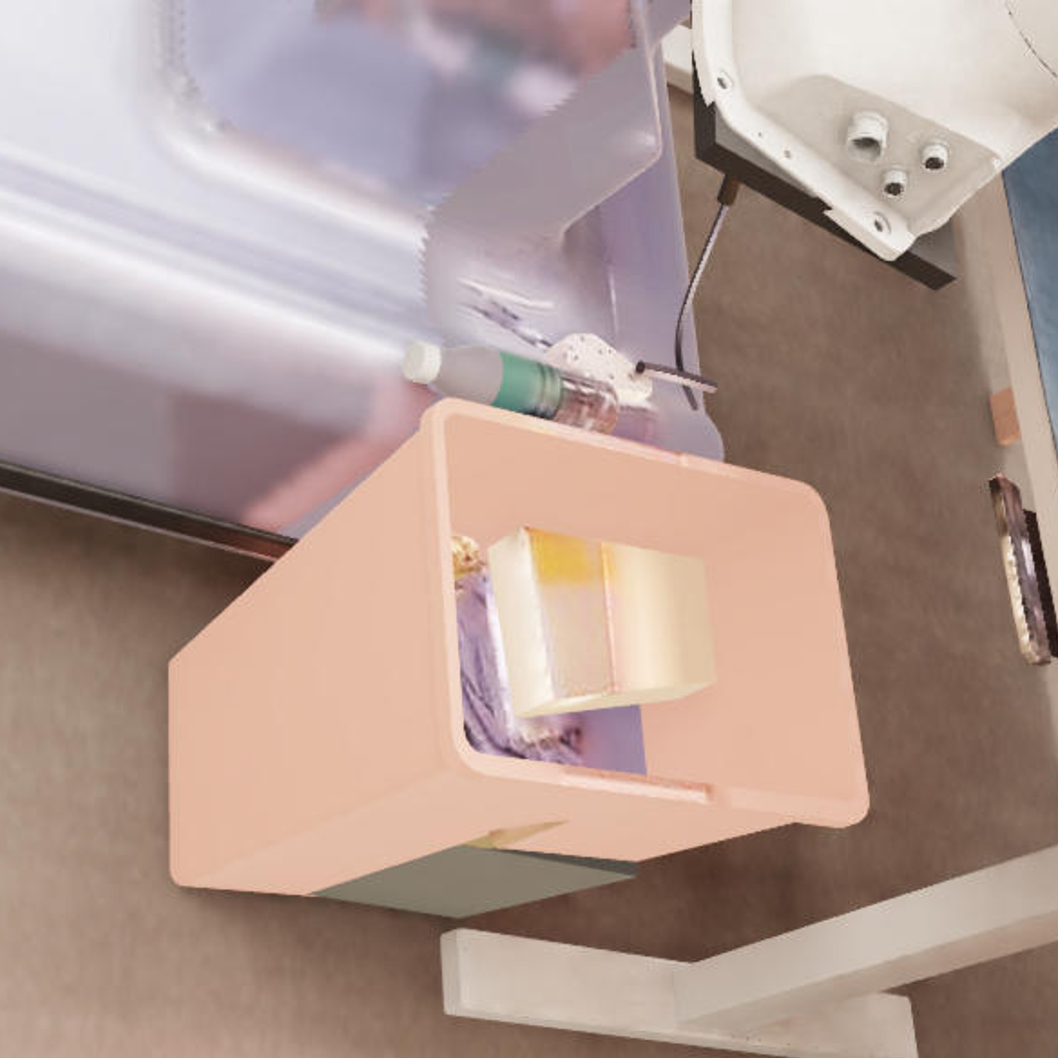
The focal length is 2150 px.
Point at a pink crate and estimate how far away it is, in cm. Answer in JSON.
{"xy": [346, 769], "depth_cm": 149.2}
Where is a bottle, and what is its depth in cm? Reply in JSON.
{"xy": [595, 412], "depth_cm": 155.5}
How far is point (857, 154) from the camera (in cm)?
123.7
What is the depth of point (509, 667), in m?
1.605
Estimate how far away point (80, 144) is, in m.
1.427
